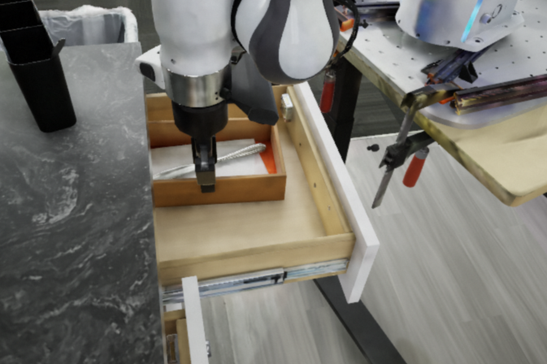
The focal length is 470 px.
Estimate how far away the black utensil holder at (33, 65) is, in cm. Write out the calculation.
Physical span ≈ 6.4 cm
Edges: (6, 60), (53, 42)
Apparent span = √((53 − 6)² + (60 − 42)²) = 50 px
Depth = focal length × physical span / apparent span = 470 × 6.4 / 50 = 60.2 cm
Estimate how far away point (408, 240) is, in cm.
167.1
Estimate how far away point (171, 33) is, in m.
0.524
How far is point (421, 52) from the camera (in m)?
0.807
